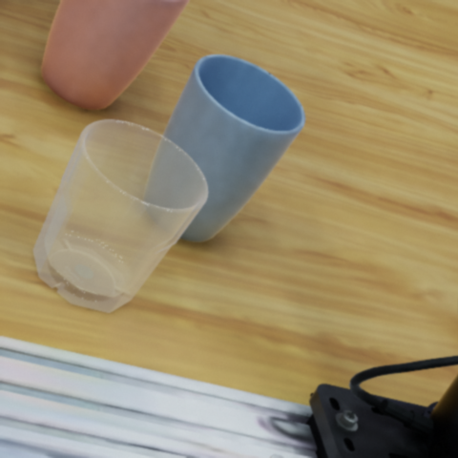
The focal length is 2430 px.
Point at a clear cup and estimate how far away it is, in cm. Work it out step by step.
Pixel: (142, 205)
Opposite edges: (55, 287), (165, 137)
Span in the image = sqrt((165 - 55)^2 + (287 - 137)^2) = 186 px
Actual span ≈ 11.3 cm
Depth = focal length * actual span / span in the image = 2430 * 11.3 / 186 = 147.6 cm
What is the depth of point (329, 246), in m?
1.657
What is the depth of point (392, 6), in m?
2.012
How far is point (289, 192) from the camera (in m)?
1.688
